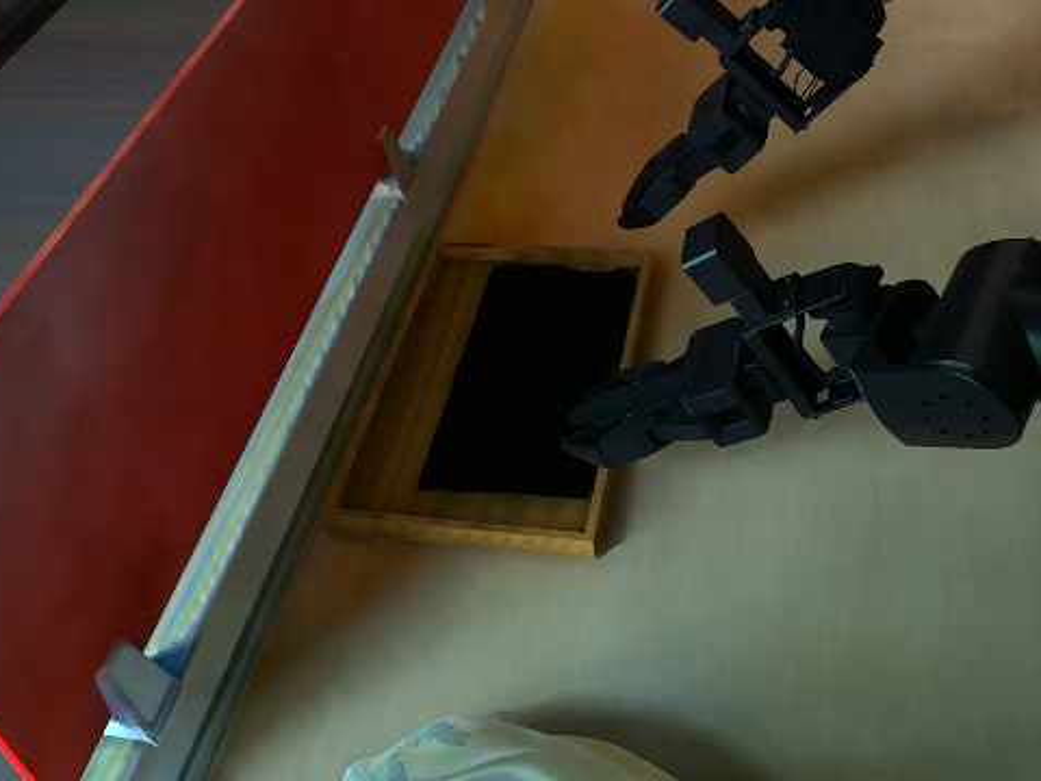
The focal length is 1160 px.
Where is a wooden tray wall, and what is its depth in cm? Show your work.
Pixel: (400, 526)
Edges: (332, 519), (583, 544)
Size in pixels = √((583 - 332)² + (544 - 519)²) = 252 px
Real size ≈ 22.3 cm
Distance from the camera = focal length · real size / size in pixels = 1160 · 22.3 / 252 = 102.7 cm
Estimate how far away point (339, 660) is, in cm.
93.6
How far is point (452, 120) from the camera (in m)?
1.437
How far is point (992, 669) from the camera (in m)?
0.858
